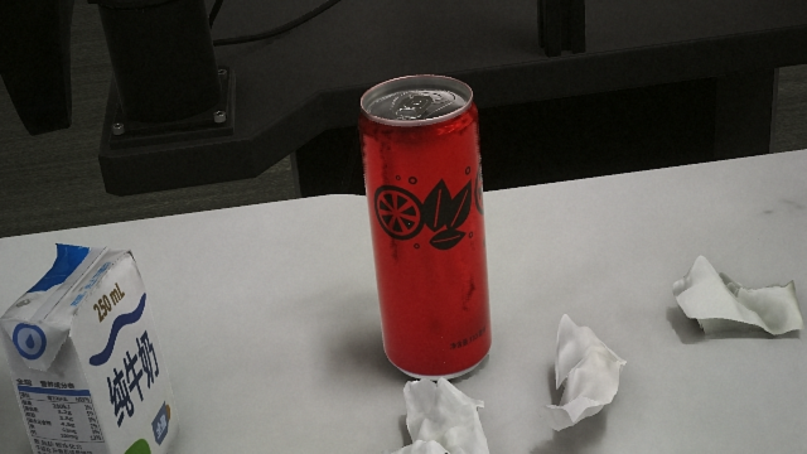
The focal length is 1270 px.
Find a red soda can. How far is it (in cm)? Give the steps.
Location: (441, 273)
Edge pixels: (370, 233), (485, 221)
Size in the image = √((485 - 370)² + (233 - 221)²) = 116 px
Real size ≈ 5.6 cm
Distance = focal length · real size / size in the image = 1270 · 5.6 / 116 = 61.3 cm
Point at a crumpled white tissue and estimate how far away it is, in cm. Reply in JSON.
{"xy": [590, 363], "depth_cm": 60.1}
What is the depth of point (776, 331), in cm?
65.6
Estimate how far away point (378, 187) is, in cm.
59.7
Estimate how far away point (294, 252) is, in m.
0.773
